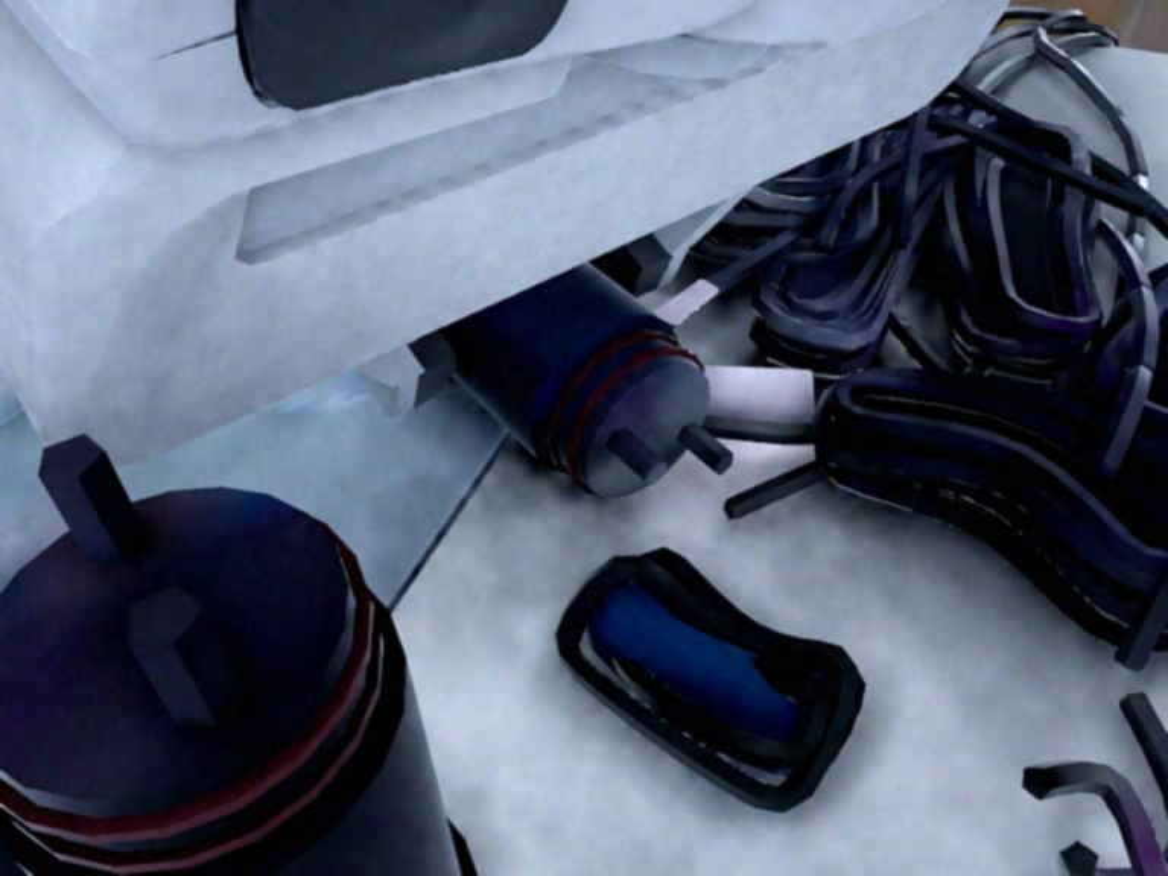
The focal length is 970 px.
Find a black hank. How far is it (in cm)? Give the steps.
Location: (888, 460)
Endpoints: (964, 532), (1048, 390)
Size in the image = √((1048 − 964)² + (532 − 390)²) = 165 px
Real size ≈ 3.7 cm
Depth = focal length × real size ÷ size in the image = 970 × 3.7 ÷ 165 = 21.8 cm
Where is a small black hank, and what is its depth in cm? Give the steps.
Location: (779, 706)
Endpoints: (570, 597), (839, 751)
Size in the image = √((839 − 570)² + (751 − 597)²) = 310 px
Real size ≈ 5.4 cm
Depth = focal length × real size ÷ size in the image = 970 × 5.4 ÷ 310 = 16.9 cm
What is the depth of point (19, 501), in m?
0.219
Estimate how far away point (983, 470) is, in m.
0.195
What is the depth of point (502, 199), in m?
0.144
